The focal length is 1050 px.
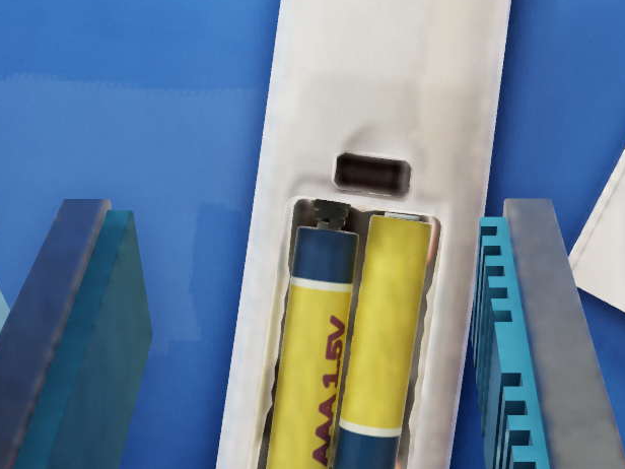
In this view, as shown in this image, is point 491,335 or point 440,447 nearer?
point 491,335

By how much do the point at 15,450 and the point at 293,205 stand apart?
8.5 centimetres

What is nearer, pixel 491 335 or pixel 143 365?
pixel 491 335

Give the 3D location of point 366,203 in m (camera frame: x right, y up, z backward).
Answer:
(0.009, 0.005, -0.166)

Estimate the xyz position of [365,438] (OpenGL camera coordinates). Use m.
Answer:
(0.009, -0.033, -0.169)

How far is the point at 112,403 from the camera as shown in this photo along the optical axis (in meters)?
0.123

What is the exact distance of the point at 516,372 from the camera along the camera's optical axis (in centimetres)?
10.8

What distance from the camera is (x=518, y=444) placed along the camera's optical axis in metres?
0.102

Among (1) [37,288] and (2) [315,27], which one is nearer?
(1) [37,288]

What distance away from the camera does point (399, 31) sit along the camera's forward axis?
16.6 centimetres

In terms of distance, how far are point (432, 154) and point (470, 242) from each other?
1.5 cm

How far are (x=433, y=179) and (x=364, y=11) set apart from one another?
0.029 meters

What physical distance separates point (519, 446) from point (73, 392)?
0.045 metres

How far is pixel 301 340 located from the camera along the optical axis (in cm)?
16.9

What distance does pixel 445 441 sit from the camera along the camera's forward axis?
169 mm

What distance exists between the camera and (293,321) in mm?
170

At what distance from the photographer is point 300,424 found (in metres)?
0.169
